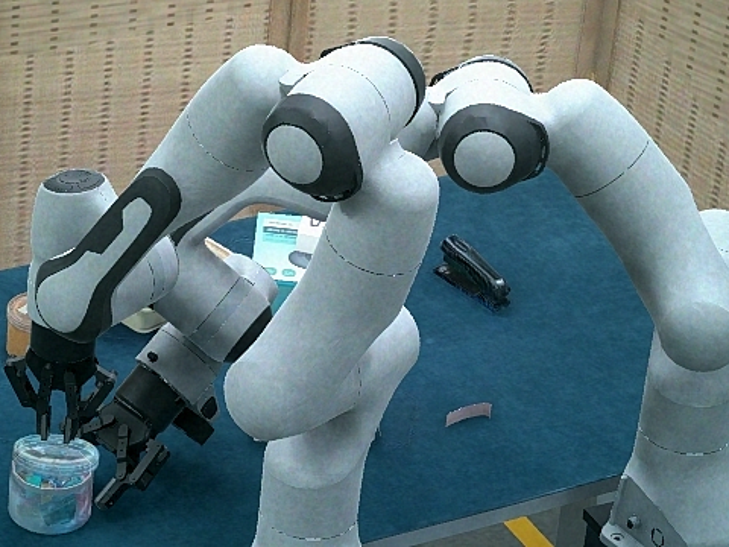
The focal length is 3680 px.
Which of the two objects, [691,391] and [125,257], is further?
[691,391]

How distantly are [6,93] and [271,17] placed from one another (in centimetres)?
41.1

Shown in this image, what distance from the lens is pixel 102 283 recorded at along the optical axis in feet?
13.050

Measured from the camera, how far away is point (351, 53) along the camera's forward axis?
3.837 meters

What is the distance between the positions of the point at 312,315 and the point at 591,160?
412mm

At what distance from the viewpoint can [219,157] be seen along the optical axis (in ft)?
12.746

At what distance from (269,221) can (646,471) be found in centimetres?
71.6

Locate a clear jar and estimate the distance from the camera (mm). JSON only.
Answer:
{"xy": [25, 509], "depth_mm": 4277}

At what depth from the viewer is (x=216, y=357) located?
4276mm

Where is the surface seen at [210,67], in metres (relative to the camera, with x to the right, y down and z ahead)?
(-0.226, -0.302, 5.395)

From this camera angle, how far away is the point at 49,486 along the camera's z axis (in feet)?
14.063

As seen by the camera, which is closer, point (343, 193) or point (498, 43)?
point (343, 193)

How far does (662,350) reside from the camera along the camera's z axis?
4290 mm

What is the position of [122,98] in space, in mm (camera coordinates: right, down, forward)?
(-353, -255, 5356)

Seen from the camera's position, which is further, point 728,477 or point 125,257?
point 728,477

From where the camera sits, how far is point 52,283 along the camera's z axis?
13.144 feet

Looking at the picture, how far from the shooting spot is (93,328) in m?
4.012

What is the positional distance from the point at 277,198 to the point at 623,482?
0.546 meters
